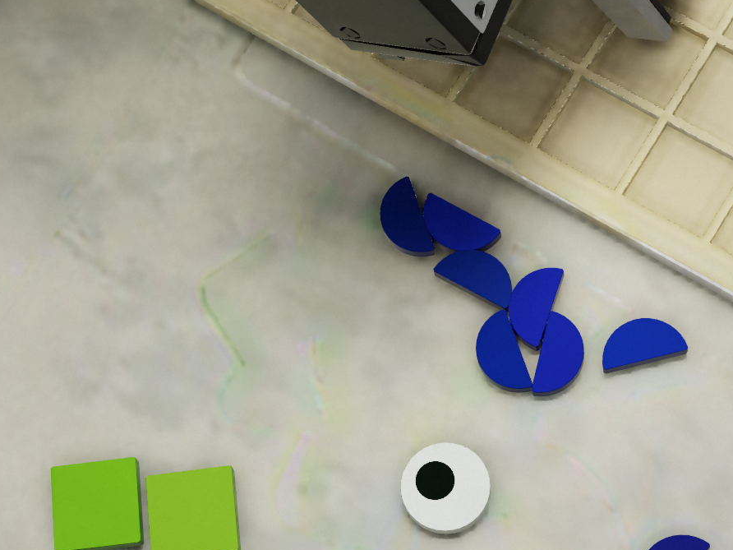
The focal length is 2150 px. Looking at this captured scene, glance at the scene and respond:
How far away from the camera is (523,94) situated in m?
0.640

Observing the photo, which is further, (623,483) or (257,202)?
(257,202)

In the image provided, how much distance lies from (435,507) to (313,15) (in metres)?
0.152

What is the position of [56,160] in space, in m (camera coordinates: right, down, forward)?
(-0.094, -0.035, 0.654)

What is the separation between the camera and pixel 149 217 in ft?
2.115

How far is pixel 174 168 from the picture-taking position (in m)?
0.649

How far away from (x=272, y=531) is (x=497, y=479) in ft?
0.215

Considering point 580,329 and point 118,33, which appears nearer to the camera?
point 580,329

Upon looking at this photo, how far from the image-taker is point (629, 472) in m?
0.604

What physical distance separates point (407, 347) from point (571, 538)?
7.3cm

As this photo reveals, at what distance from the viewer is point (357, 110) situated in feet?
2.126

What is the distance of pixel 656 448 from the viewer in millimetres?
606

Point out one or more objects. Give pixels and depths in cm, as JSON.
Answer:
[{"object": "blue half disc", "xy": [545, 282], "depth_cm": 61.9}, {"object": "green square", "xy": [203, 517], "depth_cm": 60.8}]

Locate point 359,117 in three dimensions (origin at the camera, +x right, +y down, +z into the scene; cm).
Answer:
(-0.2, -4.8, 64.7)

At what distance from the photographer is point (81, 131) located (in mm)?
656

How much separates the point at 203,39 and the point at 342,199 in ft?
0.227

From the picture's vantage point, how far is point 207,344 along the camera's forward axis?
2.067 feet
